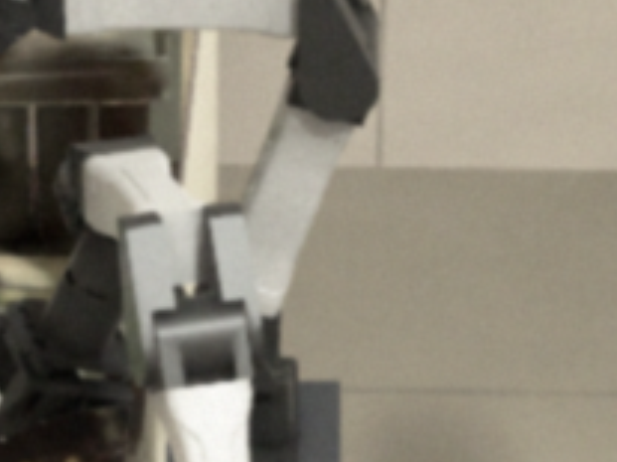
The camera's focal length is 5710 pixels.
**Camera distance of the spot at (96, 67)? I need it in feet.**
15.5

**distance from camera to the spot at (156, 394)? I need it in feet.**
13.7

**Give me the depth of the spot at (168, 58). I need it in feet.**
15.5

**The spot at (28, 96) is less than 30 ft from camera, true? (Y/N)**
Y.

